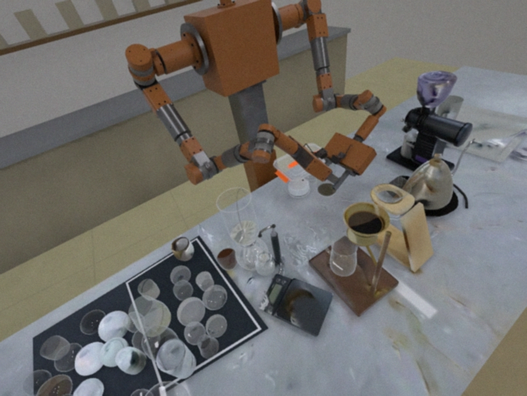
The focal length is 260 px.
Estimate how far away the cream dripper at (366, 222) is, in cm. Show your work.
Physical span ≈ 11.7 cm
Edges: (366, 202), (366, 245)
Apparent span = 245 − 202 = 43 px
Depth = focal length × physical span / apparent span = 260 × 11.7 / 43 = 70.7 cm
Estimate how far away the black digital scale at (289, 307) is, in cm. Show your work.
Physical span ≈ 18.7 cm
Edges: (269, 287), (325, 316)
Apparent span = √((325 − 269)² + (316 − 287)²) = 63 px
Depth = focal length × physical span / apparent span = 260 × 18.7 / 63 = 77.2 cm
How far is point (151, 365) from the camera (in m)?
0.711
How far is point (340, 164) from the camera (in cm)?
87.8
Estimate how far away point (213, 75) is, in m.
0.976
